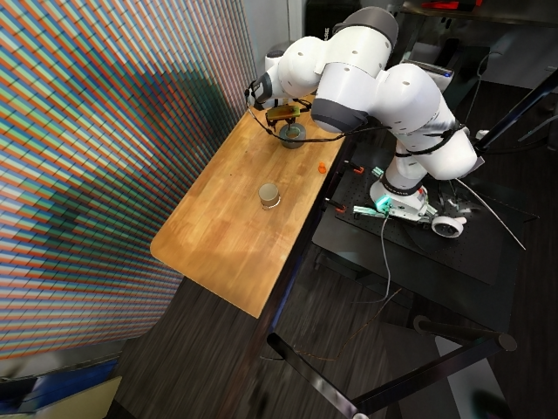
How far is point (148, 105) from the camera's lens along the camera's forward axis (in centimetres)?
95.2

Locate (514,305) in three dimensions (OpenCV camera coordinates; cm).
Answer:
(150.7, 61.6, 132.2)

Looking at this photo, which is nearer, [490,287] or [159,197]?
[490,287]

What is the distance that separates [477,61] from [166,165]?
2.505 m

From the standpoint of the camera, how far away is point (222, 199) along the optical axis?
39.83 inches

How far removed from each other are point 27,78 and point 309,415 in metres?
1.941

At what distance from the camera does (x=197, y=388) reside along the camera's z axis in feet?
4.329

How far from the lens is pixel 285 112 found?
33.34 inches

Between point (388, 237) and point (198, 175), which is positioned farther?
point (198, 175)

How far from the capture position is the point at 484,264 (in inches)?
30.43

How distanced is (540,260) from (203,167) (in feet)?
7.810

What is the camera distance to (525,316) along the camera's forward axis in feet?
4.249

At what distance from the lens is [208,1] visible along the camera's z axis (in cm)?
103.2

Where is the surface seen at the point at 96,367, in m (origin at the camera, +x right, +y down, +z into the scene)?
(-1.110, 0.961, 1.257)

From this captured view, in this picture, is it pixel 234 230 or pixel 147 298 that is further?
pixel 147 298

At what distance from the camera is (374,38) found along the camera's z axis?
0.361 metres

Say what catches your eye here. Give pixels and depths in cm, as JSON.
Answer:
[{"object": "metal container", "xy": [268, 191], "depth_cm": 92.5}, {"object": "white ring", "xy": [443, 226], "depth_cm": 79.8}]

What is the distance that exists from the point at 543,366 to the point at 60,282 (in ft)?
8.317
